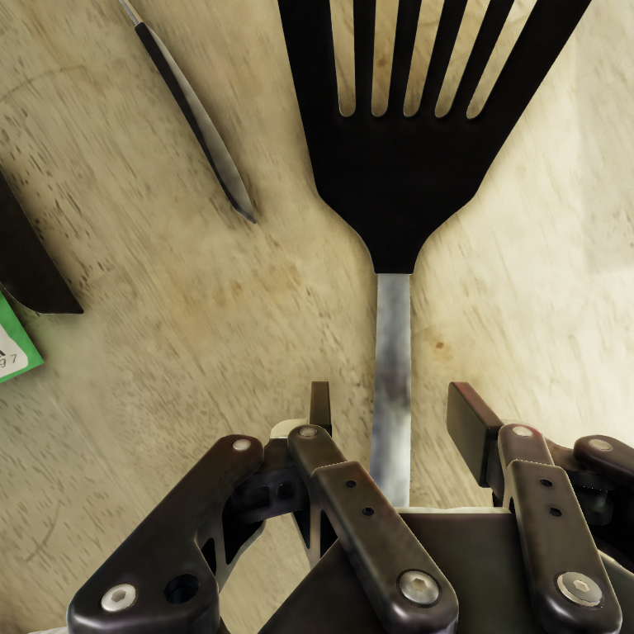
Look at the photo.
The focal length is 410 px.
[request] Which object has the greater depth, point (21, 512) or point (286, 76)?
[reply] Point (21, 512)
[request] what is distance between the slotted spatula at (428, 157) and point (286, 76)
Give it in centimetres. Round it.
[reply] 6 cm
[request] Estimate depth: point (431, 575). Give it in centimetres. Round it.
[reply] 7 cm
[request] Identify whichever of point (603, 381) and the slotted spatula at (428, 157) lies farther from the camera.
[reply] Point (603, 381)
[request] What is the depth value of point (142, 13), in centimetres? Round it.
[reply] 15 cm
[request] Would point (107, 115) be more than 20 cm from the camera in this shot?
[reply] No
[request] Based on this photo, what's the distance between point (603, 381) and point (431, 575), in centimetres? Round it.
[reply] 16 cm
